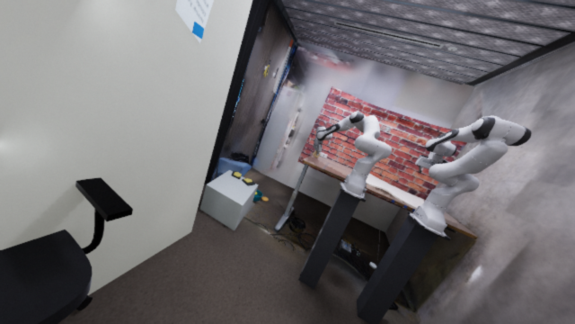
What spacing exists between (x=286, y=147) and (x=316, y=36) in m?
1.77

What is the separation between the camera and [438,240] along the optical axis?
1714 millimetres

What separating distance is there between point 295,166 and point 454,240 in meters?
2.24

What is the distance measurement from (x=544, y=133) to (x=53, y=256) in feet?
8.99

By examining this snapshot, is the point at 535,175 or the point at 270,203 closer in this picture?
the point at 535,175

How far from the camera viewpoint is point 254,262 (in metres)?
1.48

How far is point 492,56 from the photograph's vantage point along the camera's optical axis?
173.0 cm

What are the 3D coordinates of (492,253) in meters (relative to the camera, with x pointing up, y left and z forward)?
(-0.615, -1.384, 1.195)

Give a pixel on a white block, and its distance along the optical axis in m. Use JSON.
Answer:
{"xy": [231, 196], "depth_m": 1.734}

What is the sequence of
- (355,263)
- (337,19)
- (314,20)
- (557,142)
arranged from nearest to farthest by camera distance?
(557,142)
(355,263)
(337,19)
(314,20)

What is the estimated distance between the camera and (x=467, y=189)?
3.468 feet

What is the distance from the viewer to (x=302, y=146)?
10.434 ft

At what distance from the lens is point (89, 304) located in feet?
2.92

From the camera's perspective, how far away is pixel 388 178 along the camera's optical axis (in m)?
2.16

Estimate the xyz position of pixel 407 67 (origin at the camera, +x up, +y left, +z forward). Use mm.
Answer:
(1353, -1712, 2532)

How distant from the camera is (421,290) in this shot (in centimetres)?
162.7

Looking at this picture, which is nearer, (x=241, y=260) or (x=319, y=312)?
(x=319, y=312)

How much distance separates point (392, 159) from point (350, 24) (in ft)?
5.43
